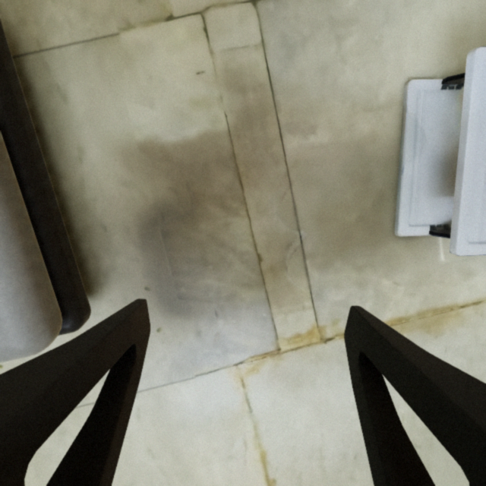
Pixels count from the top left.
- the spot at pixel x=4, y=343 offset from gripper (L/R) (cm): 30 left
- the spot at pixel x=17, y=352 fingertip range (cm): 44
- the spot at pixel x=1, y=306 left-right relation to gripper: left
